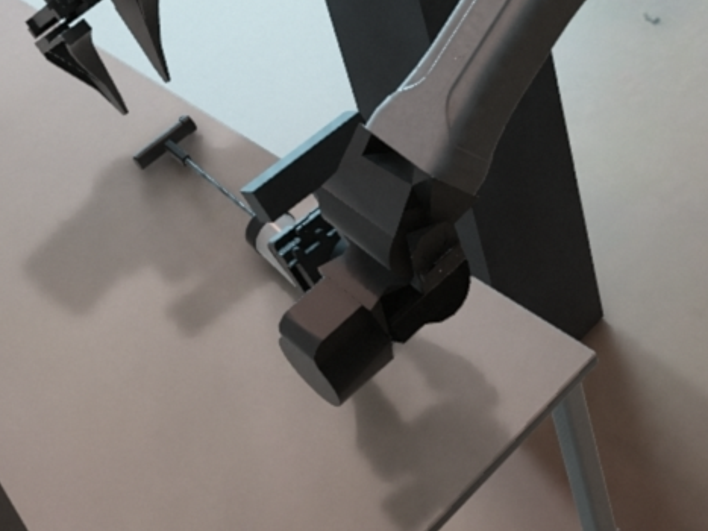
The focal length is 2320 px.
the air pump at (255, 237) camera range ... 1.7 m
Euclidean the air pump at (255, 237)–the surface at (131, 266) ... 0.1 m
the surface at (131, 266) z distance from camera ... 1.7 m
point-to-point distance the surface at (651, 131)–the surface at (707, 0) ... 0.2 m
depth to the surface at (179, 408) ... 1.6 m
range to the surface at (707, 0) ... 2.8 m
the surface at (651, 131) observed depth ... 2.7 m
